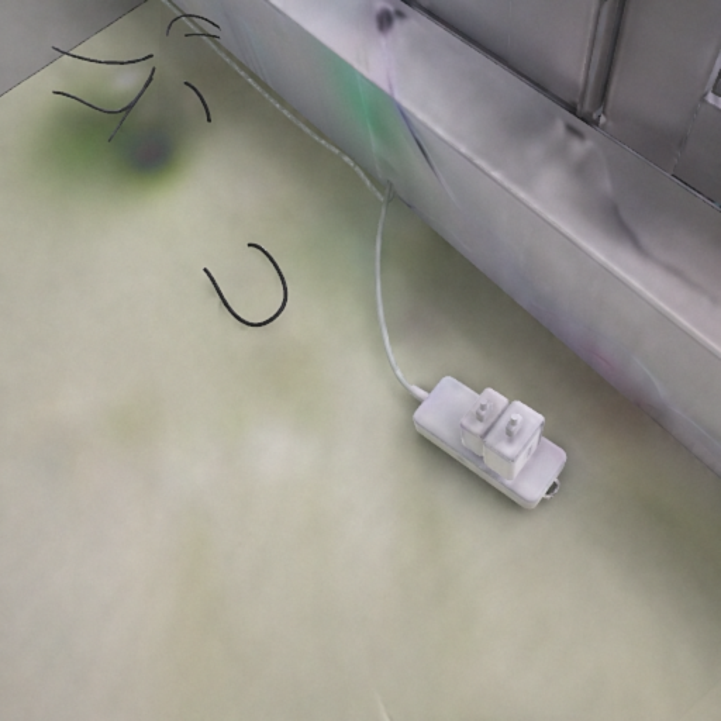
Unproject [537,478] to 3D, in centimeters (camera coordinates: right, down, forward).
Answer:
(13.3, 8.9, 47.2)

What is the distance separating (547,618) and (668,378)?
194mm

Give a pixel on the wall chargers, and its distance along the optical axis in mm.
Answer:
(483,433), 443 mm

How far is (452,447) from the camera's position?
1.622ft

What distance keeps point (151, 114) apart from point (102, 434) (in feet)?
1.354

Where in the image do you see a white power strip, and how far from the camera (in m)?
(541, 468), 0.474 m

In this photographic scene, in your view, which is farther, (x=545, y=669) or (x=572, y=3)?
(x=545, y=669)

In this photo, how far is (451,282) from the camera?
23.29 inches

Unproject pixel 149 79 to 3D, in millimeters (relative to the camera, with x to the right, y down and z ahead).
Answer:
(-266, -355, 791)

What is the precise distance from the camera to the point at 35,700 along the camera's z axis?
0.499 meters

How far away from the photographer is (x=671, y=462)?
0.487 m

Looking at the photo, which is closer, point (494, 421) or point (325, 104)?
point (494, 421)

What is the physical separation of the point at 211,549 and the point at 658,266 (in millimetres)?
404

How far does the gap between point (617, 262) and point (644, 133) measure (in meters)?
0.095

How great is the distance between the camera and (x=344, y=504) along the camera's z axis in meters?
0.520

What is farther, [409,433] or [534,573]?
[409,433]

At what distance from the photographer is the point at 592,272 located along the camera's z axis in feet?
1.421

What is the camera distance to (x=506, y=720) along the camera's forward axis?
0.435m

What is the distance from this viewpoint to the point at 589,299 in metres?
0.460
